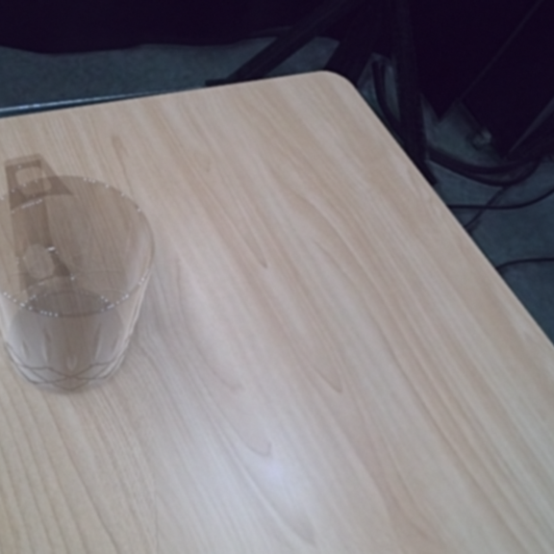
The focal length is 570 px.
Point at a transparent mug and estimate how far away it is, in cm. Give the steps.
Position in the image: (88, 271)
Endpoints: (23, 379), (90, 179)
Size in pixels = sqrt((90 - 23)^2 + (379 - 179)^2) = 211 px
Real size: about 11.4 cm
Depth = focal length * real size / size in pixels = 570 * 11.4 / 211 = 30.8 cm
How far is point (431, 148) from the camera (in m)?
1.473
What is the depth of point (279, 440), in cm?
33.3
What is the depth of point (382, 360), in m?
0.377
